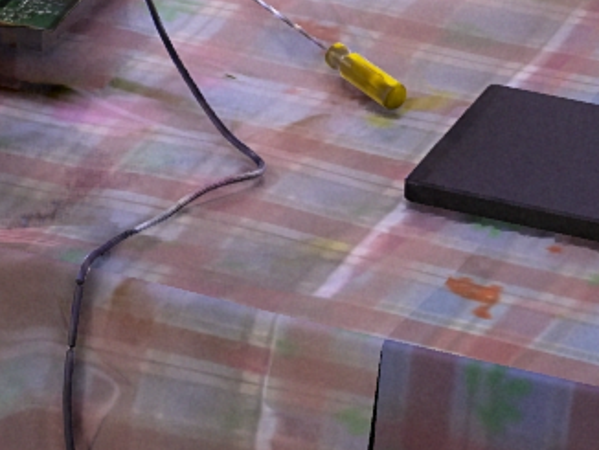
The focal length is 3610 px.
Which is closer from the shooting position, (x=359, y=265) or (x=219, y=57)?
(x=359, y=265)

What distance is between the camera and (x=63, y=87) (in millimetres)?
2452

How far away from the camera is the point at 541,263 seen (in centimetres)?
224.5

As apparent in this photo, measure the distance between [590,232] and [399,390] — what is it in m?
0.199

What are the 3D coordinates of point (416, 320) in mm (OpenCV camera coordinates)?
(70, 57, 2168)

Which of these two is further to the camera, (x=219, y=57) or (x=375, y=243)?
(x=219, y=57)

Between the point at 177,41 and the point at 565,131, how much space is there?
1.009 feet

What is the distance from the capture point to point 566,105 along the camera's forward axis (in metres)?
2.407

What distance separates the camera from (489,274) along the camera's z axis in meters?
2.230

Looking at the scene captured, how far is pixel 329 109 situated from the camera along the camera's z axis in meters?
2.436

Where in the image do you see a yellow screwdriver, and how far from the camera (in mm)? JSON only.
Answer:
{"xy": [375, 78], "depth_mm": 2433}

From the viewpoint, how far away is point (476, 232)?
89.78 inches

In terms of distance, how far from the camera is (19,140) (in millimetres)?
2384

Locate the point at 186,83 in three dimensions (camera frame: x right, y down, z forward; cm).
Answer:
(-7.5, -9.4, 238.8)

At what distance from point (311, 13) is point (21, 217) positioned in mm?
366

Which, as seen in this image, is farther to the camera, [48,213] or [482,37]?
[482,37]

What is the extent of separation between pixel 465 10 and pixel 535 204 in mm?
336

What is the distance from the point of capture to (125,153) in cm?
236.4
